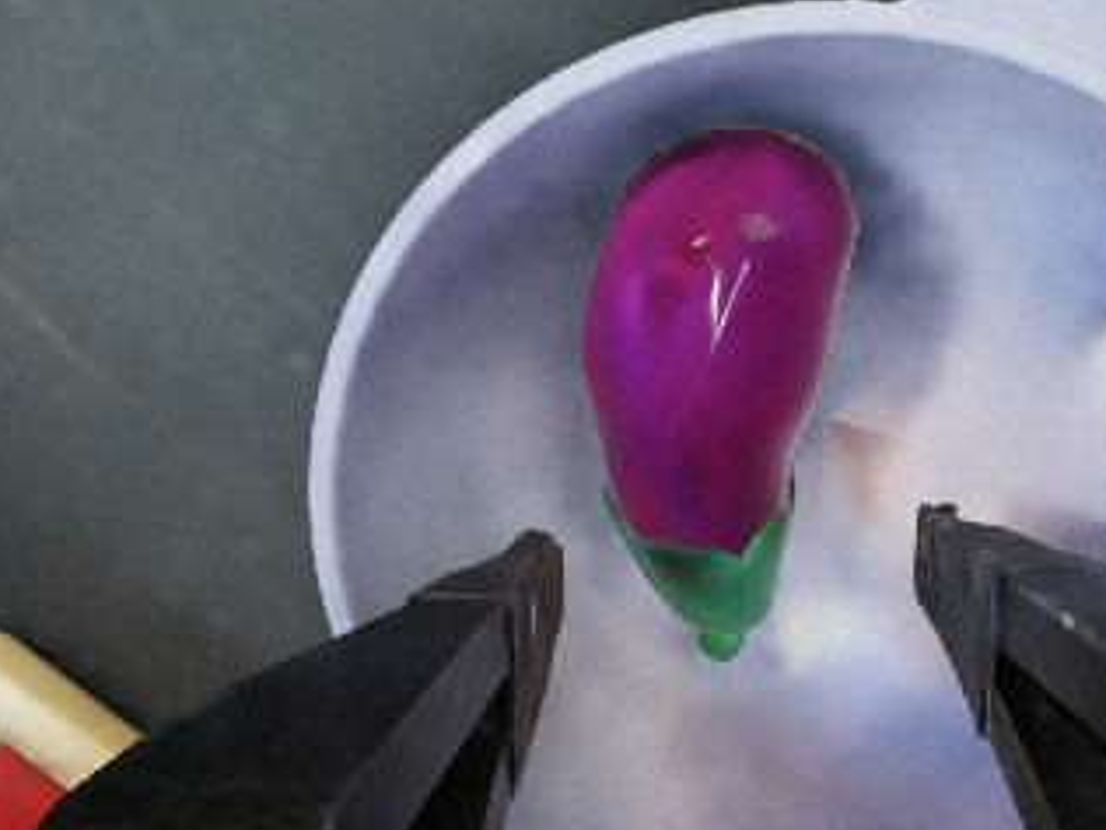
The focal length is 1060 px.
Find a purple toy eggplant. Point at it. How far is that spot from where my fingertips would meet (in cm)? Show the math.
Where the fingertips would meet: at (736, 543), depth ≈ 15.0 cm
Purple toy eggplant: at (705, 474), depth ≈ 14.1 cm
Forward = object depth − fingertip depth = 14.1 − 15.0 = -0.9 cm
Right of the fingertips ≈ -0.4 cm
Down from the fingertips ≈ -1.1 cm
Distance = √(forward² + right² + down²) = √((-0.9)² + (-0.4)² + (-1.1)²) = 1.5 cm
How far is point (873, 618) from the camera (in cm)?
17.4
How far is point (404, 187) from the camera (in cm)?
17.5
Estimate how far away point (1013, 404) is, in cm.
16.5
